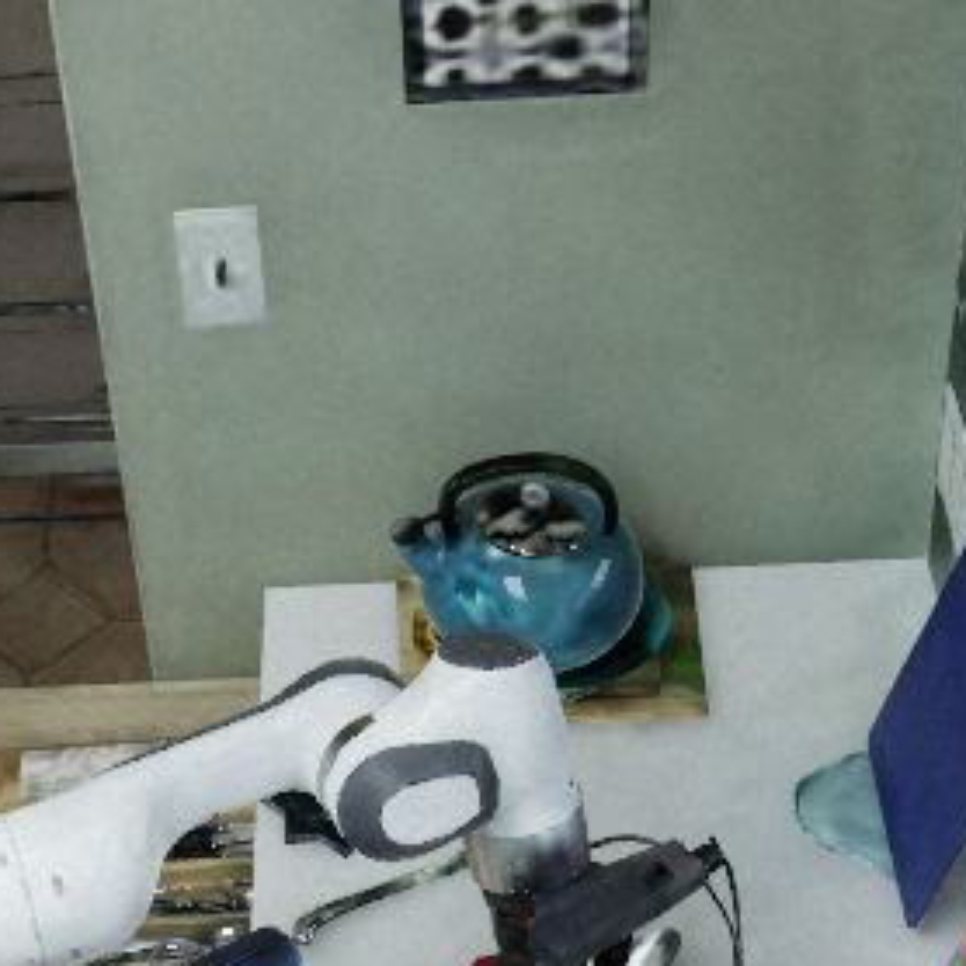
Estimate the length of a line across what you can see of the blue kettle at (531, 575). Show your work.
Actual size ≈ 20.8 cm
Endpoints: (478, 462), (575, 666)
Apparent size = sqrt((575 - 478)^2 + (666 - 462)^2) = 226 px
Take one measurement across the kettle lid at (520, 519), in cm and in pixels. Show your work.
Actual size ≈ 9.7 cm
Endpoints: (476, 519), (582, 519)
Apparent size = 582 - 476 = 106 px
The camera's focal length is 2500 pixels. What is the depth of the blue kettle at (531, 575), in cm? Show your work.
Depth = focal length * actual size / apparent size = 2500 * 20.8 / 226 = 230.1 cm
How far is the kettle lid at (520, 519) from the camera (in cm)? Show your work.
Depth = focal length * actual size / apparent size = 2500 * 9.7 / 106 = 228.8 cm
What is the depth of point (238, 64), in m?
2.087
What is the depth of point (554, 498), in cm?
228.8
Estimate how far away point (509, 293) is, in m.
2.236
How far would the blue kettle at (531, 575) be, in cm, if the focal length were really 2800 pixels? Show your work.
Depth = focal length * actual size / apparent size = 2800 * 20.8 / 226 = 257.7 cm
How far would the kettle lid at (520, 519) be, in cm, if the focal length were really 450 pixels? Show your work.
Depth = focal length * actual size / apparent size = 450 * 9.7 / 106 = 41.2 cm
